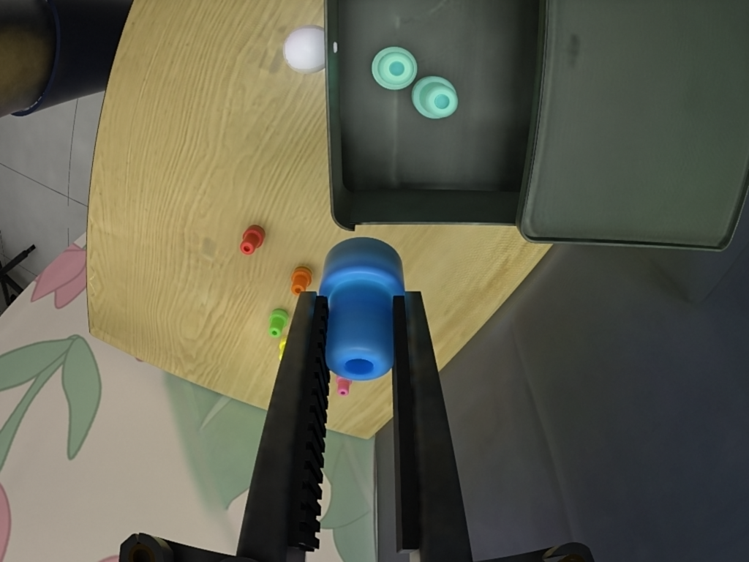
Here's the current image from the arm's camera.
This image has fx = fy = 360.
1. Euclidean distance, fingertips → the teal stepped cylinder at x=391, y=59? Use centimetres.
The teal stepped cylinder at x=391, y=59 lies roughly 14.0 cm from the fingertips.
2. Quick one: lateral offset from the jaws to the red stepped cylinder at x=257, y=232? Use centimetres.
For the fingers to line up with the red stepped cylinder at x=257, y=232, the hand should shift 13.5 cm to the left.
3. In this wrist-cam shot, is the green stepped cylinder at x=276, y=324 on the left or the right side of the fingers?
Horizontally, the green stepped cylinder at x=276, y=324 is offset from the gripper to the left.
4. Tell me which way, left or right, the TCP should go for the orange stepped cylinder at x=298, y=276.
The lateral correction needed for the orange stepped cylinder at x=298, y=276 is to the left.
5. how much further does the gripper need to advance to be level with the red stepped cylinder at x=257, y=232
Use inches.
The approach-axis offset between the TCP and the red stepped cylinder at x=257, y=232 is 10.6 in.
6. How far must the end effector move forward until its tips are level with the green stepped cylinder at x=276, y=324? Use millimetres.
The along-axis distance from the fingertips to the green stepped cylinder at x=276, y=324 works out to 231 mm.
